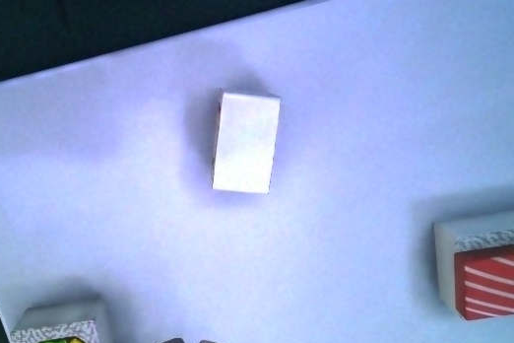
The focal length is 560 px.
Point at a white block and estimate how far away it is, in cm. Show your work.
Pixel: (249, 168)
Opposite edges: (239, 192), (250, 90)
Span in the image = √((250 − 239)² + (192 − 90)²) = 103 px
Actual span ≈ 3.6 cm
Distance from the camera = focal length × actual span / span in the image = 560 × 3.6 / 103 = 19.6 cm
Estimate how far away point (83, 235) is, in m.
0.251
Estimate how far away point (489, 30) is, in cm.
22.7
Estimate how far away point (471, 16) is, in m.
0.226
